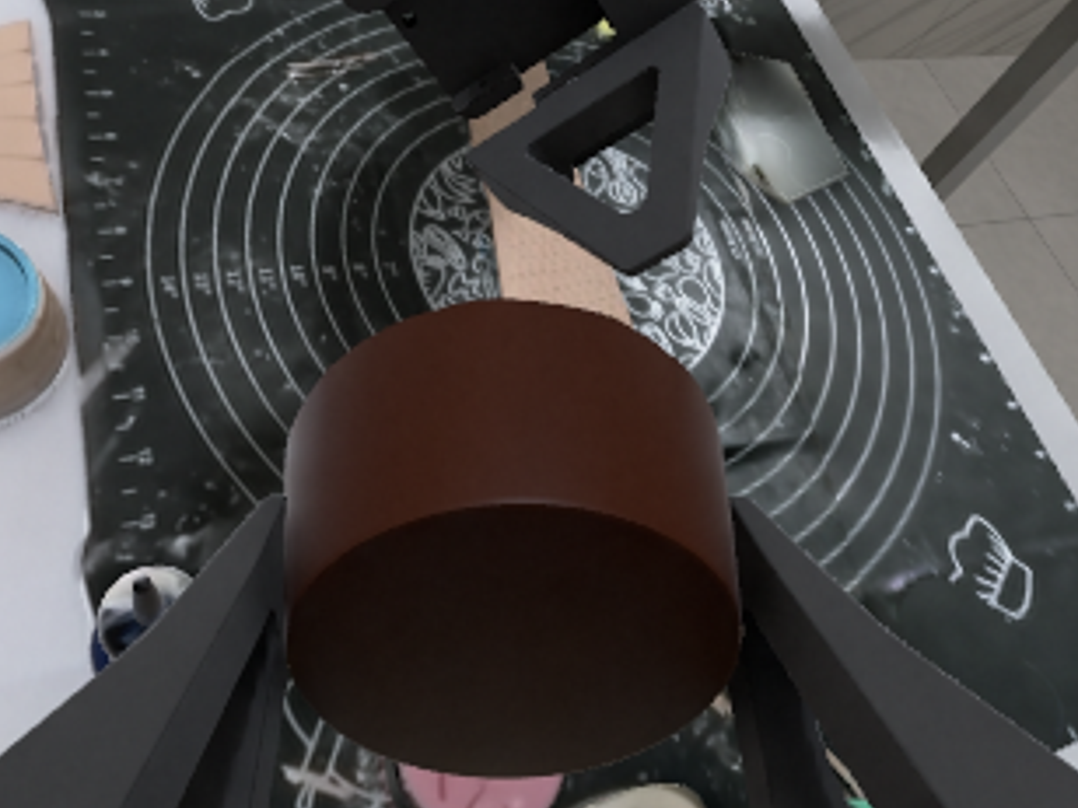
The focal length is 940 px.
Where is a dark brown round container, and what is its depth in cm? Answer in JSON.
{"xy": [460, 620], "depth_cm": 10.9}
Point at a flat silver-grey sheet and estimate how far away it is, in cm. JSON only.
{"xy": [771, 134], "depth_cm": 47.9}
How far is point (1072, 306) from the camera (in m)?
1.561
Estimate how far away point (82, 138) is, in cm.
39.5
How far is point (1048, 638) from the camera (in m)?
0.370
